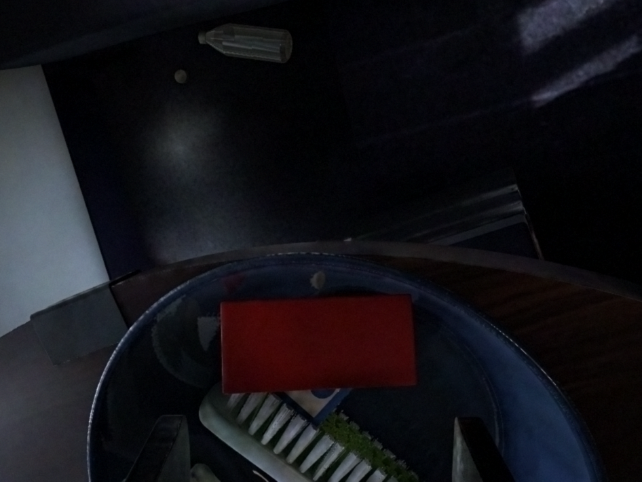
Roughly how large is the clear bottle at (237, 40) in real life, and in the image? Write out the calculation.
Actual size ≈ 20.7 cm
Opposite edges: (198, 35), (292, 47)
Size in pixels = √((292 - 198)² + (47 - 35)²) = 95 px
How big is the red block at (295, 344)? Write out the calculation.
Actual size ≈ 6.1 cm
Opposite edges: (221, 348), (413, 338)
Size in pixels = √((413 - 221)² + (348 - 338)²) = 192 px
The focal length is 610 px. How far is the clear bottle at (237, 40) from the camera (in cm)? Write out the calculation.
Distance from the camera = focal length · actual size / size in pixels = 610 · 20.7 / 95 = 132.9 cm
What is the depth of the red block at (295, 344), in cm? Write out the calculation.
Distance from the camera = focal length · actual size / size in pixels = 610 · 6.1 / 192 = 19.4 cm
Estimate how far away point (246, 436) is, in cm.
22.7
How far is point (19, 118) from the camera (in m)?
1.209
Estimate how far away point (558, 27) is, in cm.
116.6
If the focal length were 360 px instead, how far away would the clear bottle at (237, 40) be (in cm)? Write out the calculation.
Distance from the camera = focal length · actual size / size in pixels = 360 · 20.7 / 95 = 78.4 cm
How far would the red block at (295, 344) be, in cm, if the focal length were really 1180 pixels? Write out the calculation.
Distance from the camera = focal length · actual size / size in pixels = 1180 · 6.1 / 192 = 37.5 cm
